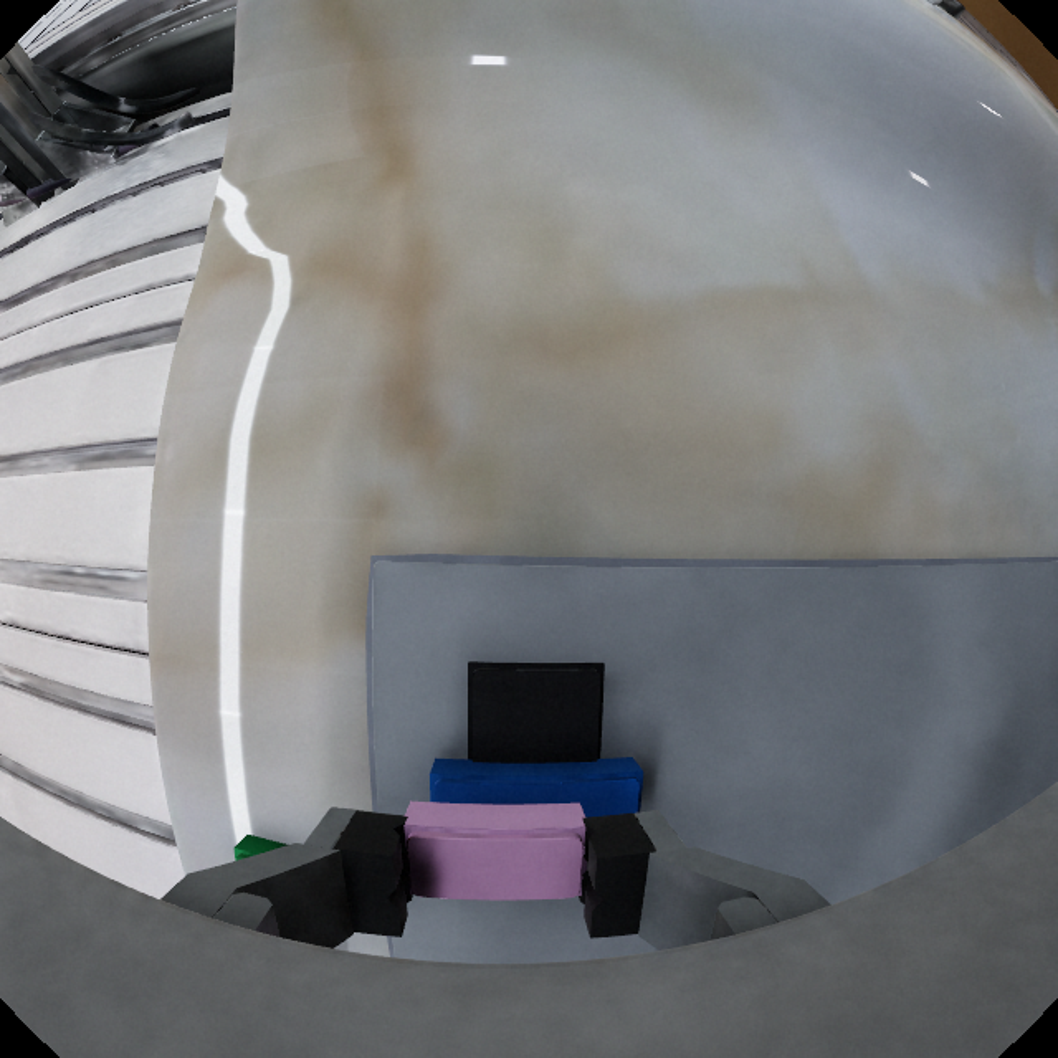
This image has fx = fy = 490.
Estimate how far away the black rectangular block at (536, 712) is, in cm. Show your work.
True size ≈ 3.2 cm
Endpoints: (468, 712), (603, 712)
Apparent size = 603 - 468 = 135 px
Depth = focal length * true size / apparent size = 490 * 3.2 / 135 = 11.6 cm
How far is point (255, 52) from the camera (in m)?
0.093
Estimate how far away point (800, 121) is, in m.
0.121
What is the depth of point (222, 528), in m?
0.112
